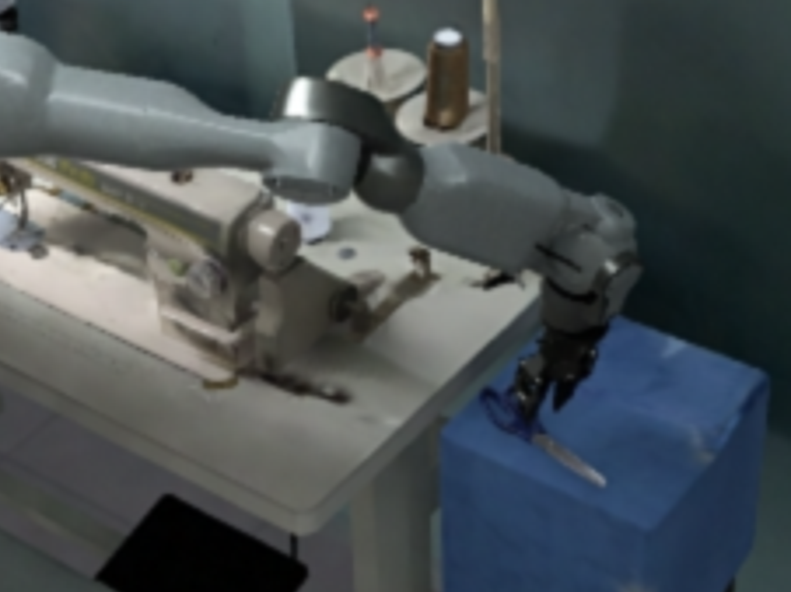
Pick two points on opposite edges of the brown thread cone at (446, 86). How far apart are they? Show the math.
Physical size ≈ 13.0 cm
Edges: (446, 28), (446, 133)
Apparent size = 133 − 28 = 105 px
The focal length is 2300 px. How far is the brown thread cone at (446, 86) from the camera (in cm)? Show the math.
Distance from the camera = focal length × physical size / apparent size = 2300 × 13.0 / 105 = 284.8 cm
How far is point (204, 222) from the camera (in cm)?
267.2
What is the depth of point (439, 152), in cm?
227.5
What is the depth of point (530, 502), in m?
2.668
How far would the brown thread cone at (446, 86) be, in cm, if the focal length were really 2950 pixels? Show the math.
Distance from the camera = focal length × physical size / apparent size = 2950 × 13.0 / 105 = 365.2 cm
